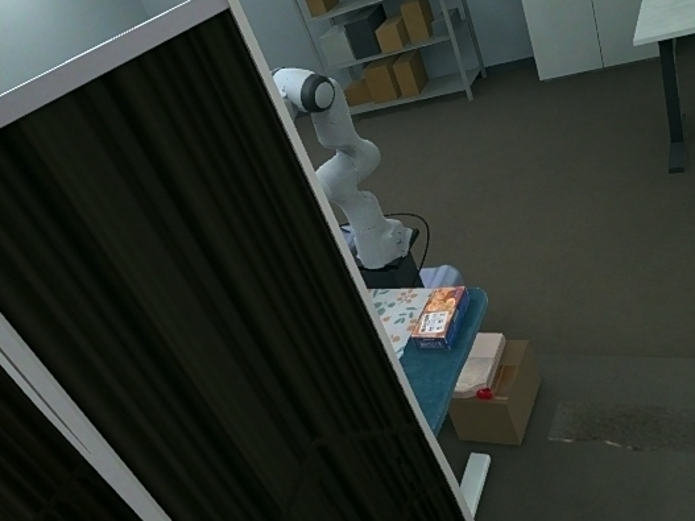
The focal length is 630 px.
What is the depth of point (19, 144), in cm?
73.7
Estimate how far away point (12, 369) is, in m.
1.232
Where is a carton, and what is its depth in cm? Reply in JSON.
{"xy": [518, 400], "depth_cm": 219.1}
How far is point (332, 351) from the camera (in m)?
1.101
